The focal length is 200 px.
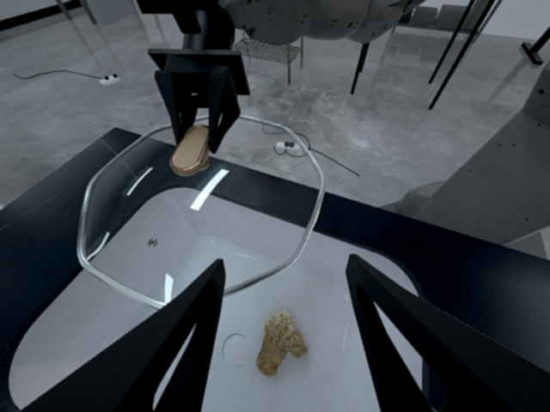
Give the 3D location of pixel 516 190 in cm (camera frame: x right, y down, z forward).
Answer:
(48.0, -3.0, 40.5)

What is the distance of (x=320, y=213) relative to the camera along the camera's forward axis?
1.073ft

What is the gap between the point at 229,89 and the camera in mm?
226

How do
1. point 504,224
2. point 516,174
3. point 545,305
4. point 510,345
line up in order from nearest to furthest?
point 510,345 → point 545,305 → point 516,174 → point 504,224

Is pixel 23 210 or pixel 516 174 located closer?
pixel 23 210

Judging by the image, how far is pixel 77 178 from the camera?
372 millimetres

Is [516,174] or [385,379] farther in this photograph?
[516,174]

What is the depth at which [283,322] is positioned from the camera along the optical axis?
13.36 inches

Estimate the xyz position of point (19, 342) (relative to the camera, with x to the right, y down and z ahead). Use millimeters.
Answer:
(-302, 162, 241)

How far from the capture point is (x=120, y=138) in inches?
17.08

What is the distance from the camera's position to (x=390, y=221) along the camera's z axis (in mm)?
318

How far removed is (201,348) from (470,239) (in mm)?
384

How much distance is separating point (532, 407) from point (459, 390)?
0.012 metres

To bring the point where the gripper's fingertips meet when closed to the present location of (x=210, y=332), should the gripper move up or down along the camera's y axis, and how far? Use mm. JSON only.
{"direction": "down", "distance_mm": 24}

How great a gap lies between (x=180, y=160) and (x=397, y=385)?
231mm

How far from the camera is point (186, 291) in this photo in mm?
75

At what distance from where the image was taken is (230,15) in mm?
261

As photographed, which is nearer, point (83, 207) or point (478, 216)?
point (83, 207)

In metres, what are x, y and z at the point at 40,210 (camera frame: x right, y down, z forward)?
(-0.382, 0.008, 0.333)

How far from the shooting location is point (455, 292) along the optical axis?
0.260 meters

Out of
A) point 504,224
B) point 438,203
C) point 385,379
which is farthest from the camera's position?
point 438,203

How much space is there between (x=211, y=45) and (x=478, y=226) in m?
0.657

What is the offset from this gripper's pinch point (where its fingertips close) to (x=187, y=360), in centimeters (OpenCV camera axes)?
(-4.0, 3.1, -2.7)

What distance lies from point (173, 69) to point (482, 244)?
464mm

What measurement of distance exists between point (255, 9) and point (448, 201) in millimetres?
610

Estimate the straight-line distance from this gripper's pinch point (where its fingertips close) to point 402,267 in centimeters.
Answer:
25.1

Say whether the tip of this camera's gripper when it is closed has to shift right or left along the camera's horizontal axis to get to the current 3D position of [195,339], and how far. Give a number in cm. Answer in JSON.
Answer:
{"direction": "left", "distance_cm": 3.9}
